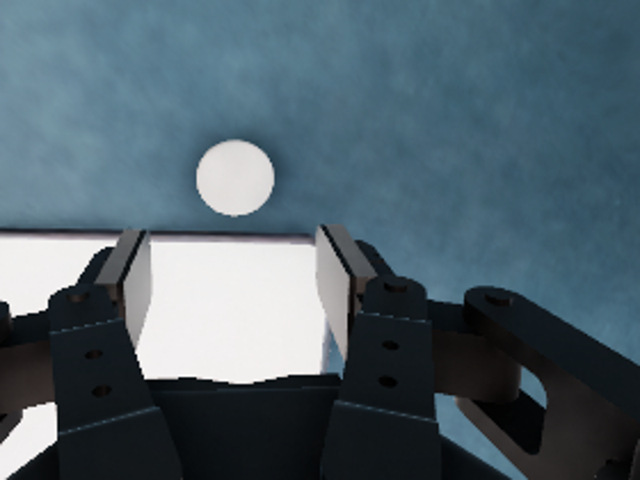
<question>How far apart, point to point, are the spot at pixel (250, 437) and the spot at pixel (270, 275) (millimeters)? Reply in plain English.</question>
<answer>Approximately 140 mm.</answer>
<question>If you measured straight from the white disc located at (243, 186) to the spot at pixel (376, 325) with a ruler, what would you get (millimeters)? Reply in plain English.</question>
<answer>Just about 112 mm.</answer>
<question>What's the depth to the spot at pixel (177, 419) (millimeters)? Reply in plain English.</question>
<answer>About 75 mm.</answer>
